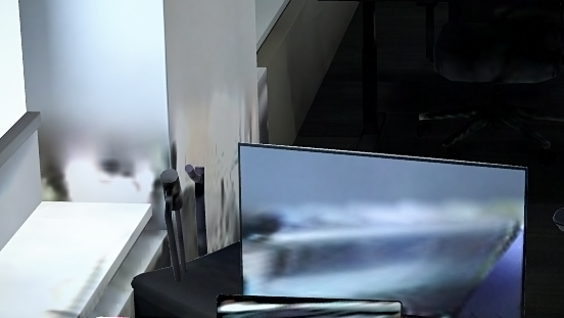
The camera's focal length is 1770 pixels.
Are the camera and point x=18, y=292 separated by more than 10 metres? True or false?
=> False
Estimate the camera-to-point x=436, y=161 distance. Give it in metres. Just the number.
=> 3.30
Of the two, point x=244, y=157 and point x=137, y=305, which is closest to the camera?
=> point x=244, y=157
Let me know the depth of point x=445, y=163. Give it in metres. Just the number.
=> 3.30
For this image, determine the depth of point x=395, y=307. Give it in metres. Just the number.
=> 3.19
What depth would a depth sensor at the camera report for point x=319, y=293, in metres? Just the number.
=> 3.44
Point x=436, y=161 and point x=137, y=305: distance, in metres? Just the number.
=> 1.35
